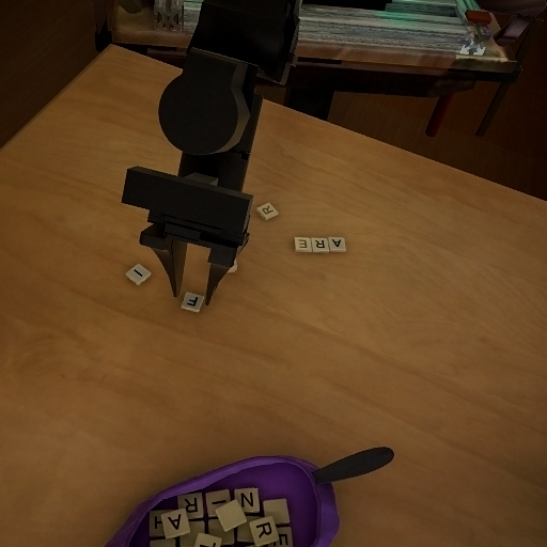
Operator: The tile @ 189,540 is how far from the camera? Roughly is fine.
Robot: 19 inches
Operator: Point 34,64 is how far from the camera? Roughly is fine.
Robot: 78 inches
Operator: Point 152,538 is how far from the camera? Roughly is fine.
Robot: 19 inches
